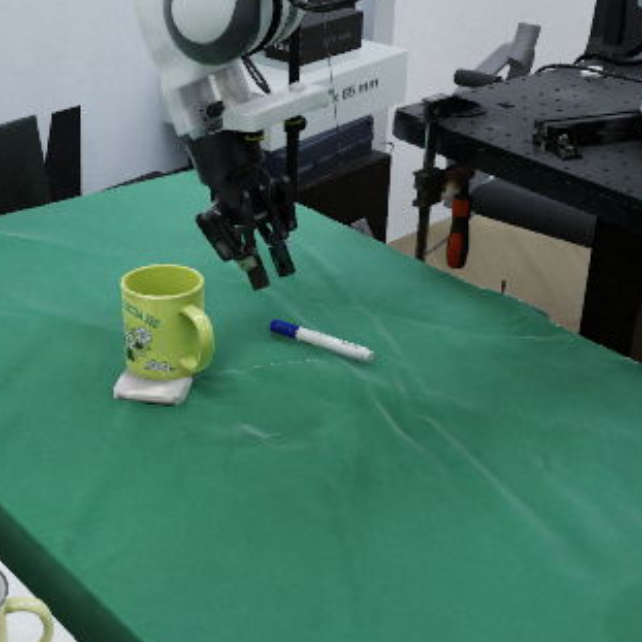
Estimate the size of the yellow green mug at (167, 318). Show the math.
Real span ~ 12.6 cm
Edge pixels: (164, 264), (171, 379)
Span in pixels = sqrt((171 - 164)**2 + (379 - 264)**2) = 115 px
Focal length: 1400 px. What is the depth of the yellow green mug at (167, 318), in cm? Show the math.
Distance from the camera = focal length * real span / span in pixels = 1400 * 12.6 / 115 = 153.4 cm
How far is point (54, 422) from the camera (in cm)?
141.4
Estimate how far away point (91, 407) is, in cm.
143.6
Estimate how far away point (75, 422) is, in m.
1.41
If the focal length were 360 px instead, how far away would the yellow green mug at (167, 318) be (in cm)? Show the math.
Distance from the camera = focal length * real span / span in pixels = 360 * 12.6 / 115 = 39.4 cm
